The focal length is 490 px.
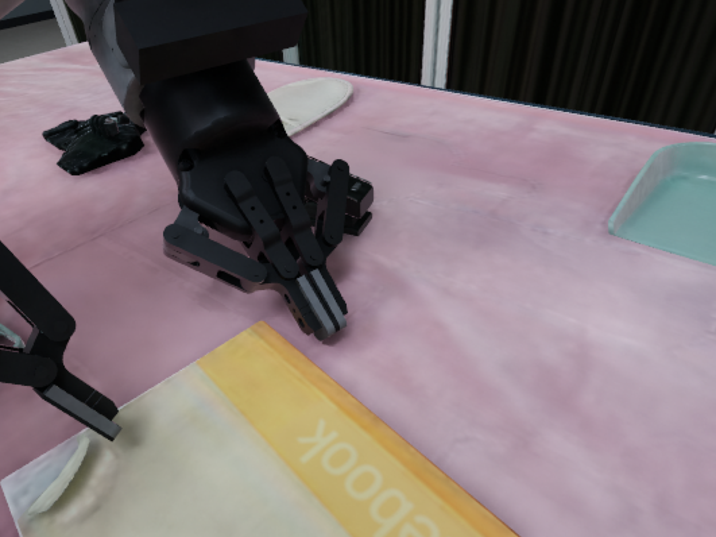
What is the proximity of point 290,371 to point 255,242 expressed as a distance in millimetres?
76

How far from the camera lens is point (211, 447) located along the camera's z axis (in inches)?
9.07

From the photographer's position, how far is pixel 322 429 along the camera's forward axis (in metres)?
0.237

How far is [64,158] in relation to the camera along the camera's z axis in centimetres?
48.9

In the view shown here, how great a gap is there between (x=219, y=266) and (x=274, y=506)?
12.2cm

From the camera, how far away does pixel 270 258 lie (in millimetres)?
272

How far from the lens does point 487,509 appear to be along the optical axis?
8.13 inches

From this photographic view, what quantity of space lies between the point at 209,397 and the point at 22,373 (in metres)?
0.091

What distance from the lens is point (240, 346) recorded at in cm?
28.2

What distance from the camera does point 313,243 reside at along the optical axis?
285mm

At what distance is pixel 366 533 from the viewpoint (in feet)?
0.652

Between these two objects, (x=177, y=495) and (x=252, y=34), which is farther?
(x=252, y=34)

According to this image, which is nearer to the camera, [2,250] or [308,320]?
[2,250]

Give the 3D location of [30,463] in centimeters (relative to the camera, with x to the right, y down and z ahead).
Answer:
(-15.7, 9.4, 22.6)

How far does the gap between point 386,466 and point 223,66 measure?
226 mm

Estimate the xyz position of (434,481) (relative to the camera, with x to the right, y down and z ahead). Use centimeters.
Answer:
(3.4, 9.3, 21.6)

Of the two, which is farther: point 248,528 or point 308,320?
point 308,320

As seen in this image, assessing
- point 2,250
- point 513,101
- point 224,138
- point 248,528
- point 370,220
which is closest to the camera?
point 2,250

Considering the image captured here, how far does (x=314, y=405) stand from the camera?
24.8cm

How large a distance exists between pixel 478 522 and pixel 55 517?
18.0cm

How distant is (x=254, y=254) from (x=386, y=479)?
0.146 metres

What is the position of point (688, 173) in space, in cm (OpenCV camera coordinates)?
(27.7, -8.0, 42.3)

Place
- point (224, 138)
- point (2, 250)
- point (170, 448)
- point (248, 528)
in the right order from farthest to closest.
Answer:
1. point (224, 138)
2. point (170, 448)
3. point (248, 528)
4. point (2, 250)
